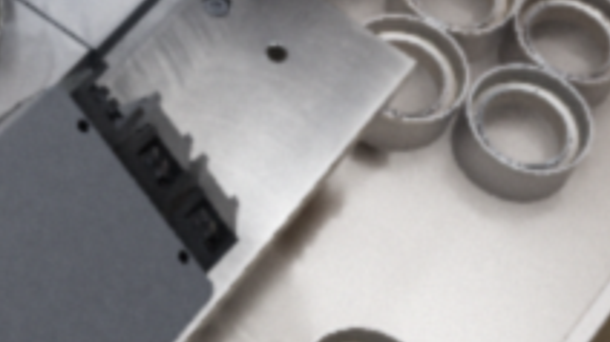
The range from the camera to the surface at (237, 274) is 31 in.
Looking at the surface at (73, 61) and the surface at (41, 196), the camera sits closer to the surface at (41, 196).
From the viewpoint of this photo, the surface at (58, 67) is 32 in away.
